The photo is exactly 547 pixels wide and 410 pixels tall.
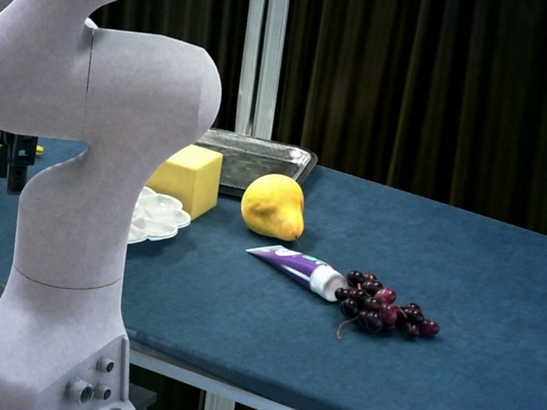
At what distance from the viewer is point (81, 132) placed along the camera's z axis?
7.707 feet

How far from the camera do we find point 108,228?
2.388m

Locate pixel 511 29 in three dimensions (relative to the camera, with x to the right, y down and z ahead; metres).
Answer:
(0.312, -0.230, 3.225)

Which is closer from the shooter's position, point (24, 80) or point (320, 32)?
point (24, 80)

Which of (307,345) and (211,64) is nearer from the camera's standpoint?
(211,64)

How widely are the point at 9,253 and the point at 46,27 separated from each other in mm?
560

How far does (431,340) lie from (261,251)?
0.262m

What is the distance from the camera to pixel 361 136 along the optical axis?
10.881 ft

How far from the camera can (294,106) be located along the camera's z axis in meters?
3.320

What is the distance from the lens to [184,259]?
112.57 inches

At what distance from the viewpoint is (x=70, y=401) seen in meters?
2.412

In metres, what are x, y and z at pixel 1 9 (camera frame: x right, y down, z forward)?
(-0.289, -0.207, 2.615)

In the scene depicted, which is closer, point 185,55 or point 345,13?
point 185,55

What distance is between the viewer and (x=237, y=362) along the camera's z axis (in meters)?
2.624

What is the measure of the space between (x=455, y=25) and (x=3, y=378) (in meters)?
1.077

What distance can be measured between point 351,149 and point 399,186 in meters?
0.082

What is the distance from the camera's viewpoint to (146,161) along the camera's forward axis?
2.362 m
